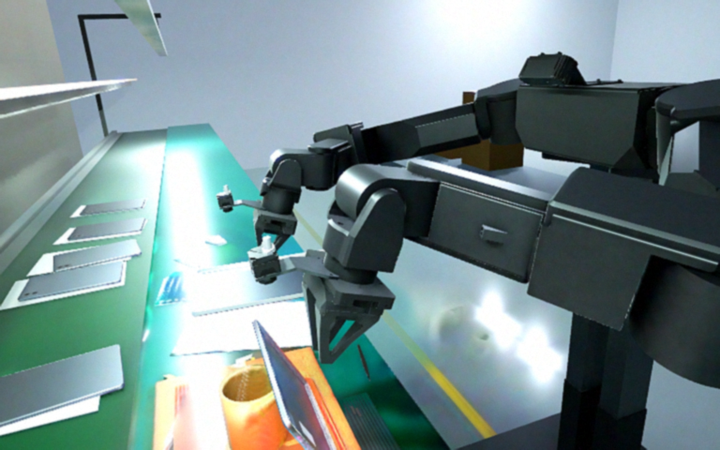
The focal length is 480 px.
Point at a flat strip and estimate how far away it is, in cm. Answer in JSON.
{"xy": [186, 412], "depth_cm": 78.2}
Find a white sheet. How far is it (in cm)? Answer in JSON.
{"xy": [9, 298], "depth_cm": 132.0}
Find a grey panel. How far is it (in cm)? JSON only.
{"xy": [101, 372], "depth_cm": 95.1}
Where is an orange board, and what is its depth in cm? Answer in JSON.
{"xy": [348, 440], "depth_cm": 71.1}
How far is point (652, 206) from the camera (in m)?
0.36
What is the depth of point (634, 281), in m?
0.35
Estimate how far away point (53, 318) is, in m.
1.20
